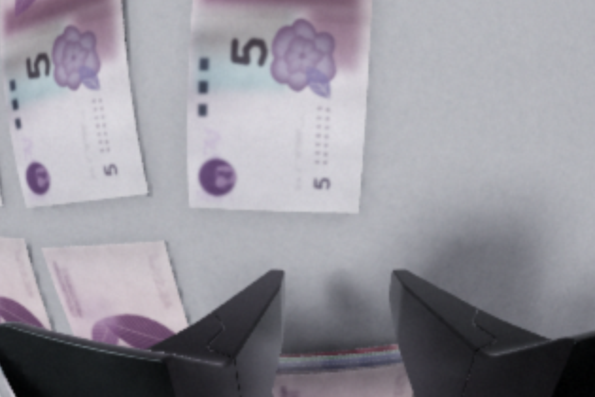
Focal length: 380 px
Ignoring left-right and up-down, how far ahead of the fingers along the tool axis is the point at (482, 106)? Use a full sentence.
Ignoring sideways offset, the point at (482, 106) is ahead of the fingertips along the tool axis by 0.040 m.
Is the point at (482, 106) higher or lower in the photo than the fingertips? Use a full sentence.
The point at (482, 106) is higher in the photo.
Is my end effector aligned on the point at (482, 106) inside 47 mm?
No
